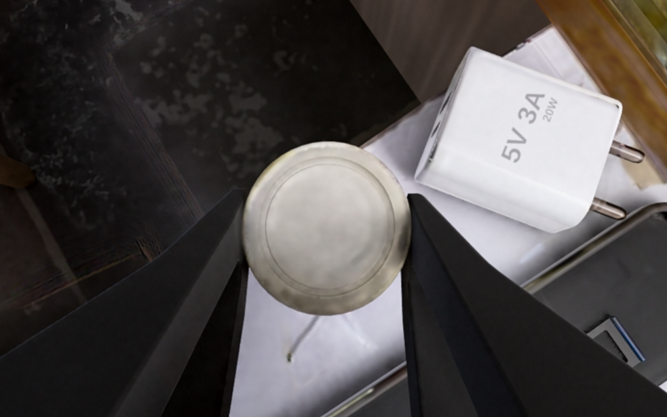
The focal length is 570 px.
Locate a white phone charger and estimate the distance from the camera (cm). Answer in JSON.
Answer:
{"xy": [479, 133], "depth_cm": 15.9}

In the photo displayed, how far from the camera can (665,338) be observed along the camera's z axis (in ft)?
0.577

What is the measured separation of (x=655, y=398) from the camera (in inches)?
2.15

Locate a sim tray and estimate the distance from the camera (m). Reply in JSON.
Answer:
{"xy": [632, 356], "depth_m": 0.173}

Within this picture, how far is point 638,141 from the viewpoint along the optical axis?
0.619 ft

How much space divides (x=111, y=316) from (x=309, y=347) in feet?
0.383

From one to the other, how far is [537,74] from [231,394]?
12.1 cm

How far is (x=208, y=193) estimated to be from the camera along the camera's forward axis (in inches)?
36.36

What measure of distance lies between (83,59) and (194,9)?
0.202 metres

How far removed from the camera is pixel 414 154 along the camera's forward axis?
18.7 centimetres

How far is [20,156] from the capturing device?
929 mm

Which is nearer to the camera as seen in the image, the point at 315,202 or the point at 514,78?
the point at 315,202

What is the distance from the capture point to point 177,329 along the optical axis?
0.068 meters

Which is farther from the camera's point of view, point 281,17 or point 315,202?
point 281,17

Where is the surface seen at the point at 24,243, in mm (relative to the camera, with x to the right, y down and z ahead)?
(-489, 56, 906)

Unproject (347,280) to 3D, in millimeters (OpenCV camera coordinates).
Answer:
(3, 13, 102)

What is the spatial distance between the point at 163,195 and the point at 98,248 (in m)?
0.130

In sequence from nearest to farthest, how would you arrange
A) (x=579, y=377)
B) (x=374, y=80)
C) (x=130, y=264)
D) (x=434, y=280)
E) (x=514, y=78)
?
1. (x=579, y=377)
2. (x=434, y=280)
3. (x=514, y=78)
4. (x=130, y=264)
5. (x=374, y=80)

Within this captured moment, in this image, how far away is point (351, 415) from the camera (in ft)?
0.560
